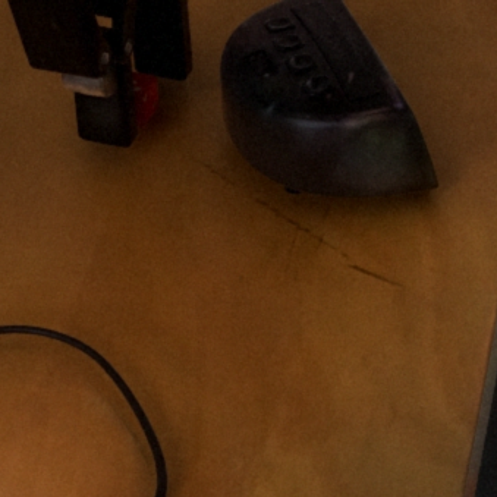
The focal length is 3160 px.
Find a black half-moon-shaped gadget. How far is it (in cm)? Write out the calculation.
Position in the image: (274, 88)
Edge pixels: (246, 160), (389, 74)
Size in pixels = √((389 - 246)² + (160 - 74)²) = 167 px
Actual size ≈ 6.0 cm
Depth = focal length · actual size / size in pixels = 3160 · 6.0 / 167 = 113.5 cm
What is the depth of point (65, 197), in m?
1.14
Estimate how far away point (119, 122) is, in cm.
114.6
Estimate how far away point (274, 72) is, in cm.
112.5
